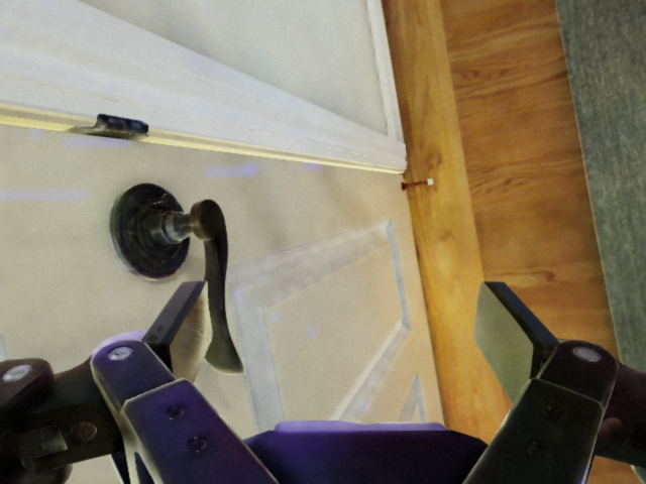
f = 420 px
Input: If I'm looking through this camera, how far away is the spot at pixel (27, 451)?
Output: 8.5 centimeters
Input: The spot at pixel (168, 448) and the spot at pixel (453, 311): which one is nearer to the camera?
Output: The spot at pixel (168, 448)
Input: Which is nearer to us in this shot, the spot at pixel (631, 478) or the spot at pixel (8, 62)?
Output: The spot at pixel (8, 62)
